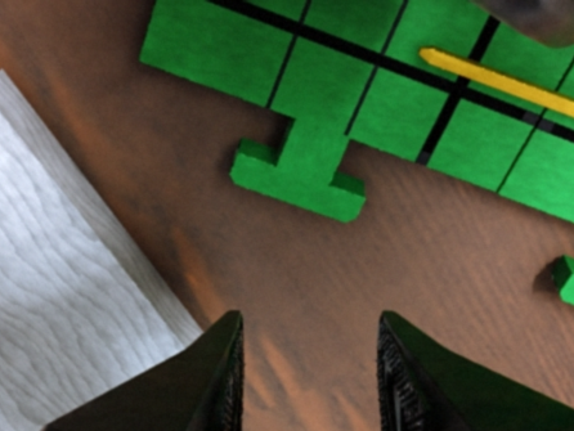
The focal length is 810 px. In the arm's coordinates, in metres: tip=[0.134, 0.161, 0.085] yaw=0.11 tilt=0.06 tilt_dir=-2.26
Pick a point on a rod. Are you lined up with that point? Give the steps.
Rod: pixel (539, 94)
Spot straight below the gripper: (316, 132)
Error right in the image ≈ 0.071 m
Error up in the image ≈ 0.017 m
Image right, in the arm's axes = (cos(yaw), sin(yaw)) = (cos(0.11), sin(0.11)) = (0.994, 0.110)
Image up, in the arm's axes = (-sin(yaw), cos(yaw)) = (-0.110, 0.994)
Move = error right * image right + error up * image up = 0.071 * (0.994, 0.110) + 0.017 * (-0.110, 0.994) = (0.069, 0.025) m
New position = tip + move = (0.134, 0.161) + (0.069, 0.025) = (0.203, 0.186) m
Distance to move = sqrt(0.069^2 + 0.025^2) = 0.073 m
Lined up (within 0.02 m)? 0.073 >= 0.02, so no
